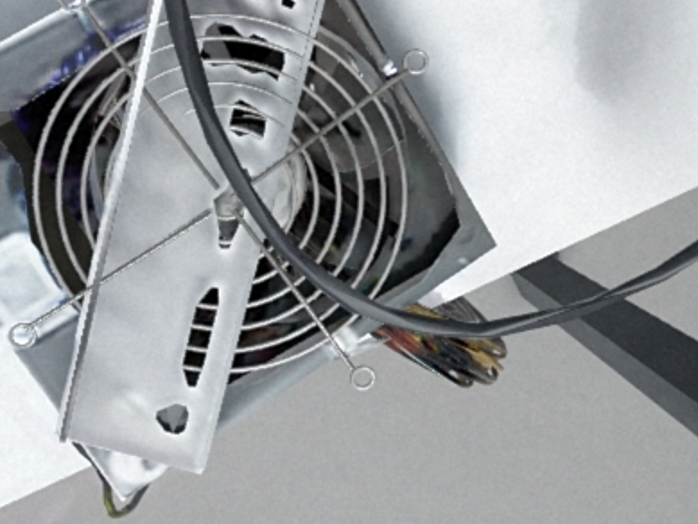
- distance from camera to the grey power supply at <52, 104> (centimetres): 34.2
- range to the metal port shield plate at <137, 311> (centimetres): 33.8
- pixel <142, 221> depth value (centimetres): 33.5
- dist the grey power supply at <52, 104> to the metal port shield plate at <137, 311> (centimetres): 7.2
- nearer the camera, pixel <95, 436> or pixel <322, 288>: pixel <322, 288>
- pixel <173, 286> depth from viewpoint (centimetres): 33.9
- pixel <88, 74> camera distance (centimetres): 34.2
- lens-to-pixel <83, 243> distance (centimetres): 38.2
